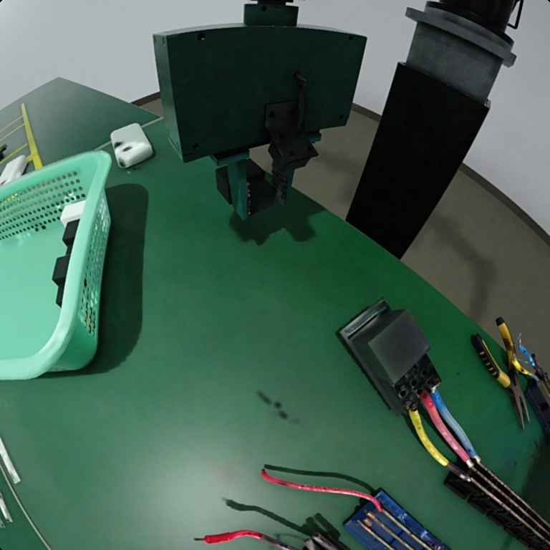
Not the pixel distance, the real one: how far is the surface at (x=156, y=170) from the white rounded block located at (x=131, y=137)?
[a] 4.7 in
[b] 9.5 in
[c] 19.2 in
[d] 2.3 in
a

Would you say the yellow handled pliers located at (x=517, y=394) sits under 4 in away from the camera?
[a] No
[b] Yes
a

depth of the green plastic basket located at (x=29, y=324)
[a] 4.6 in
[b] 20.7 in
[c] 44.1 in
[d] 9.7 in
d

Estimate depth: the surface at (x=132, y=152).
[a] 56.3 in
[b] 104.8 in
[c] 30.2 in
[d] 16.2 in
d

Distance of the surface at (x=156, y=170) from the lens?
[a] 28.4 in
[b] 5.8 in
[c] 16.8 in
[d] 9.9 in
c

